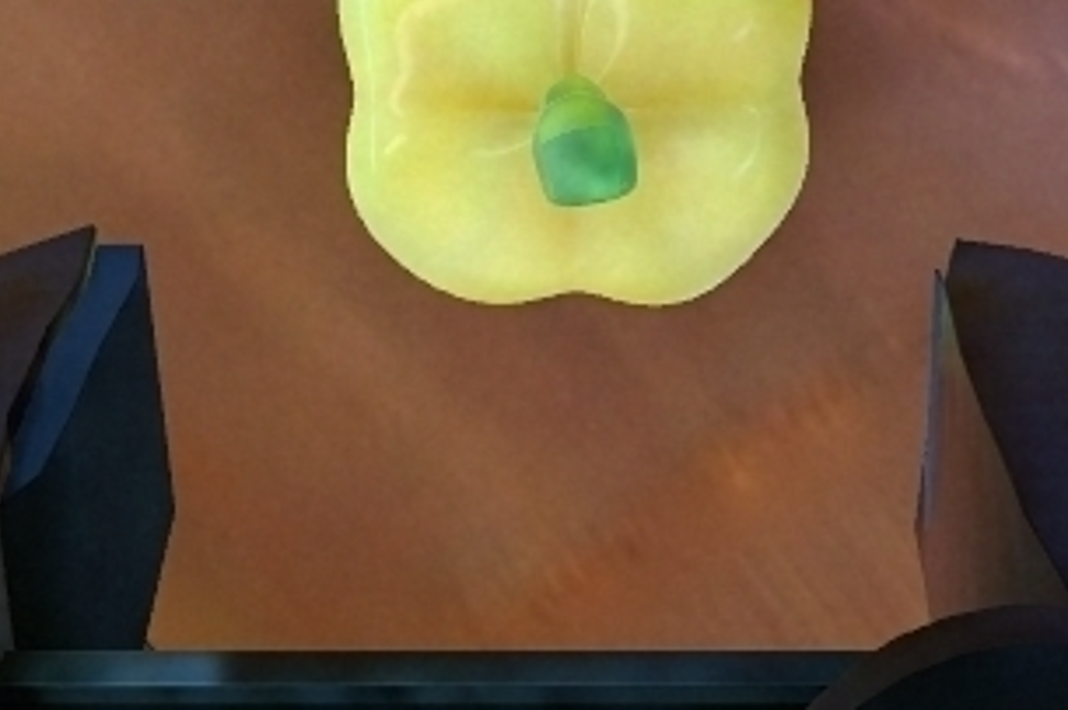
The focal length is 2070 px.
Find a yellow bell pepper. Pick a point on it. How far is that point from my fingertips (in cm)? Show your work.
Where the fingertips would meet: at (545, 388), depth ≈ 14.3 cm
Yellow bell pepper: at (505, 148), depth ≈ 19.5 cm
Ahead = object depth - fingertip depth = 19.5 - 14.3 = 5.2 cm
Right of the fingertips ≈ -0.6 cm
Down from the fingertips ≈ -1.8 cm
Distance = sqrt(ahead^2 + right^2 + down^2) = sqrt(5.2^2 + (-0.6)^2 + (-1.8)^2) = 5.5 cm
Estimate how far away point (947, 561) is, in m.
0.127
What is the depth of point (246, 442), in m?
0.265
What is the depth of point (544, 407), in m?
0.264
